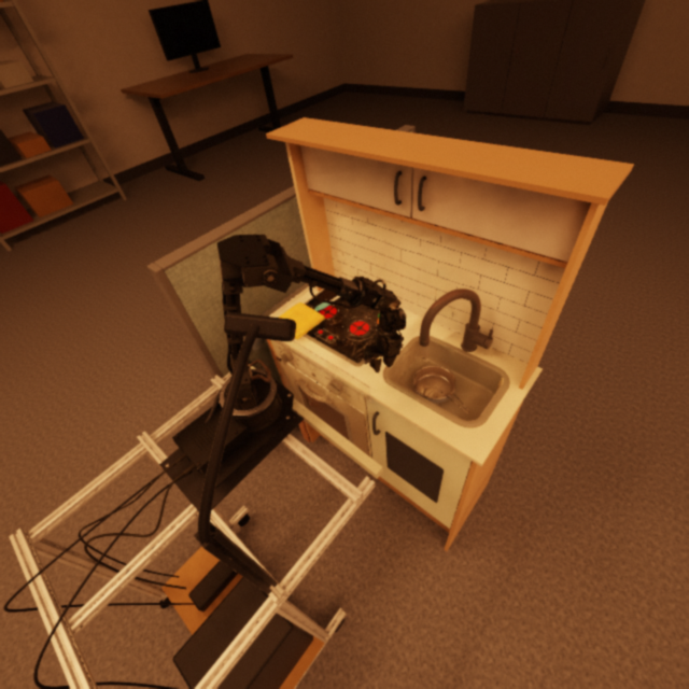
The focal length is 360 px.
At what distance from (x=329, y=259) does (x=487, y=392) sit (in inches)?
21.95

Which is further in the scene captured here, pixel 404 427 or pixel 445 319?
pixel 445 319

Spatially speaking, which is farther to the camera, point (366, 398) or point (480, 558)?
point (480, 558)

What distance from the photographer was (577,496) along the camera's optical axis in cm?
120.5

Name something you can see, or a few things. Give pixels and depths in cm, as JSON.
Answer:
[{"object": "silver metal pot", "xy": [429, 389], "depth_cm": 86.5}]

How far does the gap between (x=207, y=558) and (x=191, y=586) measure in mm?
78

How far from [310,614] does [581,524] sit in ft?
2.90

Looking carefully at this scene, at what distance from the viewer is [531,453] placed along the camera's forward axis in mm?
1322

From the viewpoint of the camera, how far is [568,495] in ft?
3.97

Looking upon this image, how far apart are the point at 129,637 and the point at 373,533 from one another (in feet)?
2.56

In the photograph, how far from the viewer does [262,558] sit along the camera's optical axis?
118.1 cm

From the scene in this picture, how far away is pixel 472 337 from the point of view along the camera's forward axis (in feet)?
2.69

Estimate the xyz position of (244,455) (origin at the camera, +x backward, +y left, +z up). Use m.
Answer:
(-0.690, 0.190, -0.212)

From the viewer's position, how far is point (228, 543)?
407 millimetres

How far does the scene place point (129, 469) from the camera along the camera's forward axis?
1.46m

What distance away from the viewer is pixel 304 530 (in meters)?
1.23

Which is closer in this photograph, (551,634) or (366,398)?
(366,398)

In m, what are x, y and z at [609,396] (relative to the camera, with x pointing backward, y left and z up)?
(-1.446, -1.059, -0.208)
